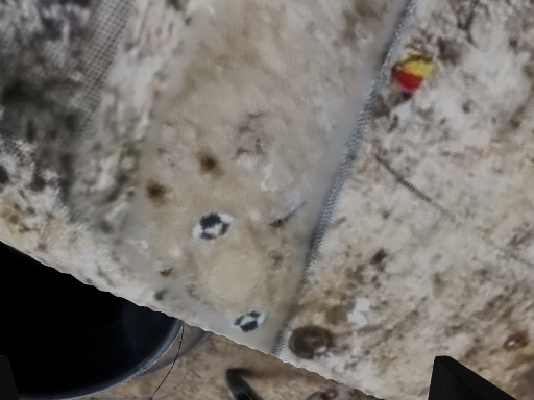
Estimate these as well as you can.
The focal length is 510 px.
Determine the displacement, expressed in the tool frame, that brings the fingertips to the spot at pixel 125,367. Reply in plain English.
Move 12.4 cm left, 25.7 cm down and 29.7 cm forward.
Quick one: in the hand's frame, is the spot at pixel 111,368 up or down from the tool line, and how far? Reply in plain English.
The up/down move of the end effector in its own frame that lines it up with the spot at pixel 111,368 is 26.4 cm down.
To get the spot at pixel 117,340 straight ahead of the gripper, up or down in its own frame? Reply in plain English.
In the end effector's frame, the vertical direction toward the spot at pixel 117,340 is down.
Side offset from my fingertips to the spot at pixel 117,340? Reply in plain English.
Just about 14.2 cm left.
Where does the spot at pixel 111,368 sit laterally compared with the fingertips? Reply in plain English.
Estimate: 14.1 cm left.
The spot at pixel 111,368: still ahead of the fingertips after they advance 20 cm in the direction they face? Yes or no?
yes
